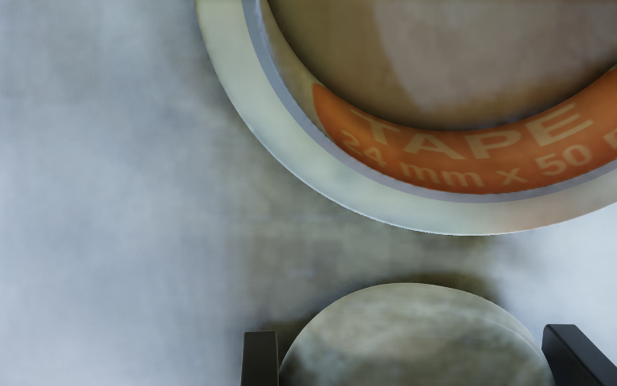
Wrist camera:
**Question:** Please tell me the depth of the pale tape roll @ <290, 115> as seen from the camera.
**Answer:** 113 mm

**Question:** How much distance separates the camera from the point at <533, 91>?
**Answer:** 139 mm

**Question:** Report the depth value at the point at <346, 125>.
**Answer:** 127 mm

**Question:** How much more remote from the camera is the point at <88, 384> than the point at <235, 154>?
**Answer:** 28 mm

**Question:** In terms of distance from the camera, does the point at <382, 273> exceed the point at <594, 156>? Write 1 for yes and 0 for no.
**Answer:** 1

